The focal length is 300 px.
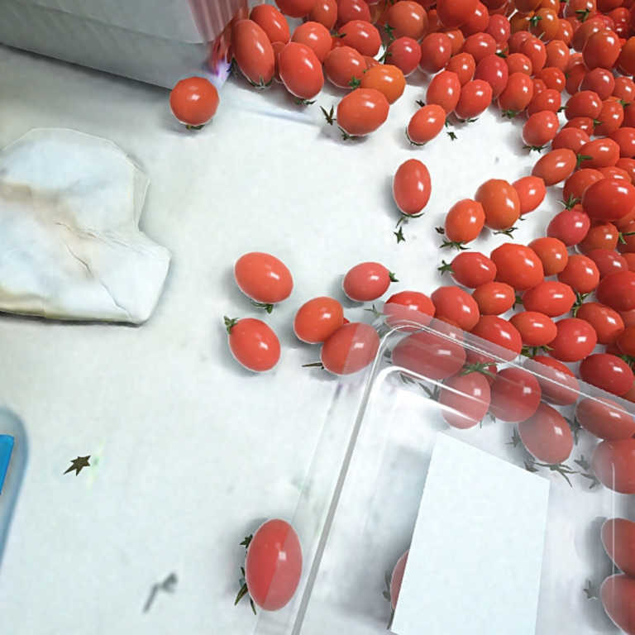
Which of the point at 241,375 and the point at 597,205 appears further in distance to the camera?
the point at 597,205

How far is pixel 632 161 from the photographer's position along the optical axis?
0.234 meters

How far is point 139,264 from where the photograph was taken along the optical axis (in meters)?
0.154

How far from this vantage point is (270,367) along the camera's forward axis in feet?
0.479

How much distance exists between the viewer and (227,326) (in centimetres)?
14.7

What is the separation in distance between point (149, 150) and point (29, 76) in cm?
8.6

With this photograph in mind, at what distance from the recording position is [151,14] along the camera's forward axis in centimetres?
14.9

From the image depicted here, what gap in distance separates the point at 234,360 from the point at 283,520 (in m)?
0.077

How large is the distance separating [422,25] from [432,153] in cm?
10.6

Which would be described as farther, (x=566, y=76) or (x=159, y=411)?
(x=566, y=76)

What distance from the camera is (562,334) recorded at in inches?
6.96

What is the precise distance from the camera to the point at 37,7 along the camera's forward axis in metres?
0.163

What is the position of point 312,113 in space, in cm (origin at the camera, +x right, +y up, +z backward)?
(-0.4, 14.8, -21.7)

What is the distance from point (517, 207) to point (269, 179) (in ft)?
0.524

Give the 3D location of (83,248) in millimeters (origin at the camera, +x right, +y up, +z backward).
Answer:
(-115, 34, -148)

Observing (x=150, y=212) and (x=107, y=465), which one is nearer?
(x=107, y=465)

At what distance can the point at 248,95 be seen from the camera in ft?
0.694
